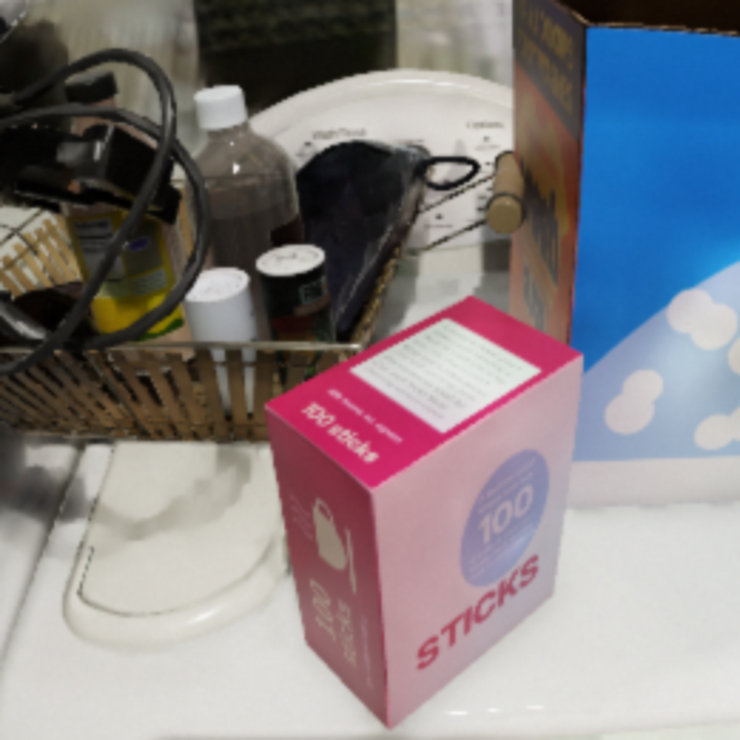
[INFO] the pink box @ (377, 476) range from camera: 10.6 in
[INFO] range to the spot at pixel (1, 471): 21.2 in
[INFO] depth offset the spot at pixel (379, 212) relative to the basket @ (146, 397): 3.9 in
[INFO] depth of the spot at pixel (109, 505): 18.8 in
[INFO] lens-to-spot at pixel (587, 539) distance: 17.0 in
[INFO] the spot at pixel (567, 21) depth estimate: 13.1 in
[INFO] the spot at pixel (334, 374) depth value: 12.7 in
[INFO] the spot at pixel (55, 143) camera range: 14.3 in
